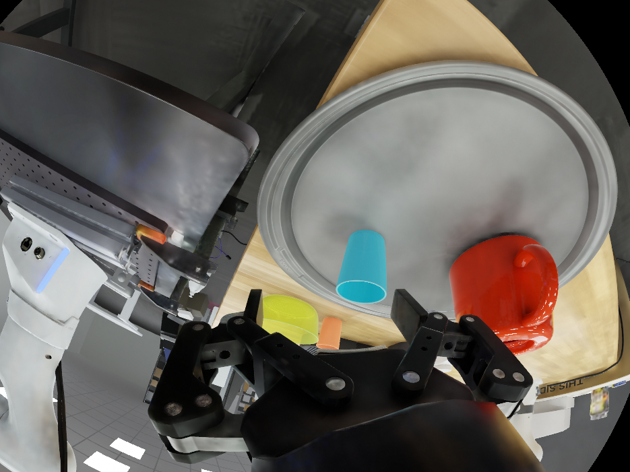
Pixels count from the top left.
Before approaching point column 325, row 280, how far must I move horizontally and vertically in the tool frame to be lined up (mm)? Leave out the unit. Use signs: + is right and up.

+19, -40

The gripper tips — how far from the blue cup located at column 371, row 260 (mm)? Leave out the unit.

48

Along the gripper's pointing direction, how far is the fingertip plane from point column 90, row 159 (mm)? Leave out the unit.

67

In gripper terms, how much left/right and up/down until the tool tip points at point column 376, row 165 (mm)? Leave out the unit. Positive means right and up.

+32, +88

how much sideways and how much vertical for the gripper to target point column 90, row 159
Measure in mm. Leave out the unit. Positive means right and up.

-238, +116

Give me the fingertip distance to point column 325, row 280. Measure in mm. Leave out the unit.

134

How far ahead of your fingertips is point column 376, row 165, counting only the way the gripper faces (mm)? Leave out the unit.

10

